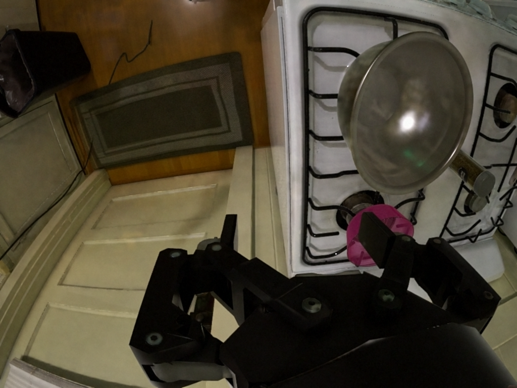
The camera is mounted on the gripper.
camera-to-spice container @ <464, 168> distance: 32 cm
offset to the spot at pixel <360, 5>, gripper frame: Right by 10 cm / up by 22 cm / forward by 14 cm
wrist image vertical delta from the tool axis to the metal container @ <425, 88>: Up by 12 cm
the metal container @ <425, 88> horizontal offset from tool tip: Right by 19 cm
TCP correction for the spot at pixel <334, 18>: Right by 8 cm / up by 20 cm
the stove grate @ <390, 17> L/R of the fingertips: Right
